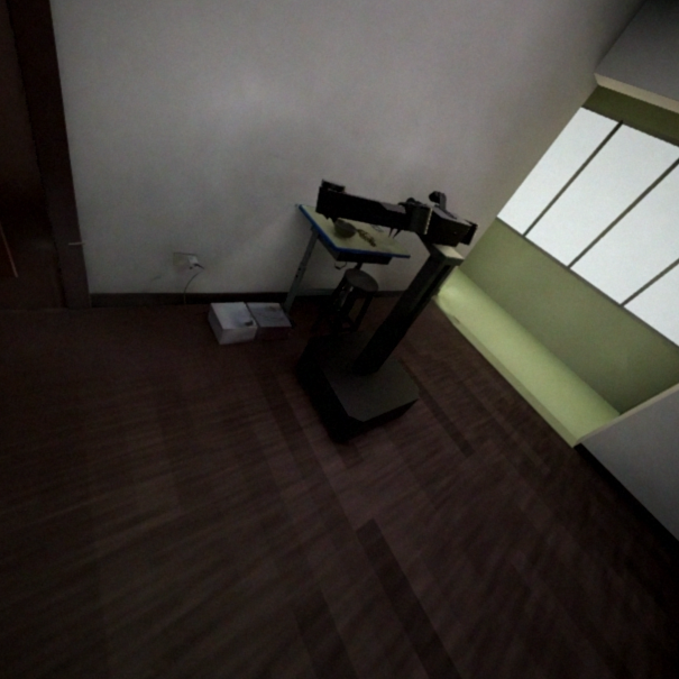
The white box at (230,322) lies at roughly 5.9 ft from the camera.
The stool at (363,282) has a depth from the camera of 6.2 ft.
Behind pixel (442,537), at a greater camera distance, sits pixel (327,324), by 2.8 ft.
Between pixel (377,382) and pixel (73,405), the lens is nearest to pixel (73,405).
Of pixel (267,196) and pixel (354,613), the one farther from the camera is pixel (267,196).
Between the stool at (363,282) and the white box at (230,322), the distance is 2.8 ft.
